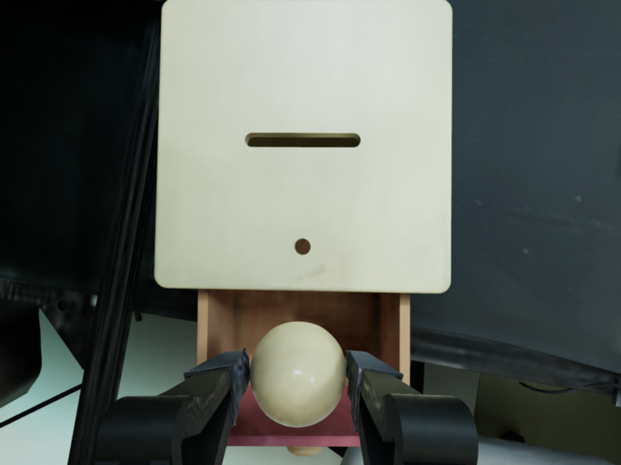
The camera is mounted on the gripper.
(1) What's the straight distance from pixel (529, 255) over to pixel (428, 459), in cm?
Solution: 25.7 cm
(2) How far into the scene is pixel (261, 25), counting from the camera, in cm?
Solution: 23.1 cm
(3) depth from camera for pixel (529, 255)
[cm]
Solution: 33.4 cm
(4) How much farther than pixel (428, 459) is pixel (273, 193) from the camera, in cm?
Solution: 11.1 cm
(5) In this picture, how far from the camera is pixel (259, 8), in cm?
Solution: 23.1 cm
